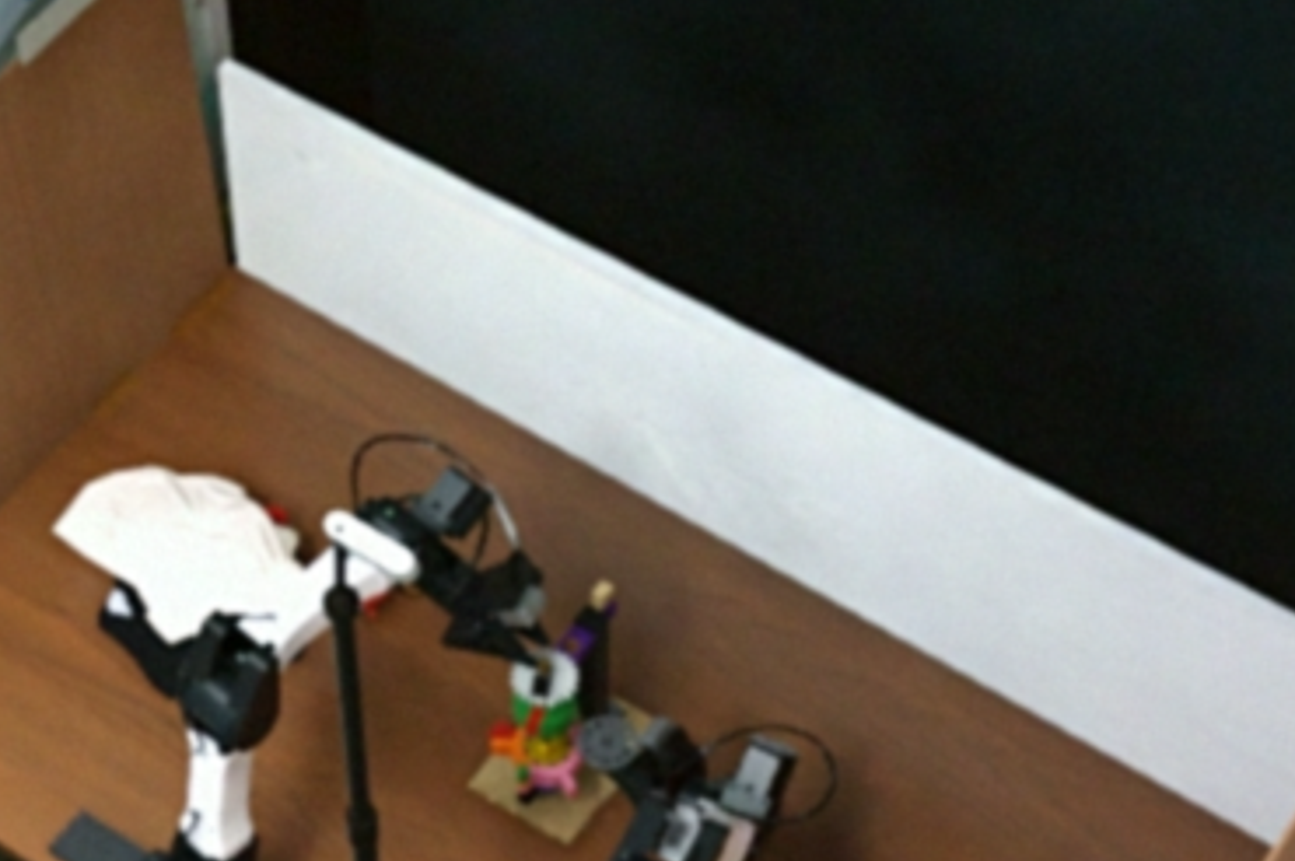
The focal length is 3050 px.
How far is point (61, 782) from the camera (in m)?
3.529
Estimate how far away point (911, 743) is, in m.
3.554
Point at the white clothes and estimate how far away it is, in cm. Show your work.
Pixel: (159, 540)
Endpoints: (139, 587), (235, 486)
Apparent size = √((235 − 139)² + (587 − 486)²) = 139 px
Physical size ≈ 17.6 cm
Depth = focal length × physical size / apparent size = 3050 × 17.6 / 139 = 386.2 cm
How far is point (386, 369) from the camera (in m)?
3.903
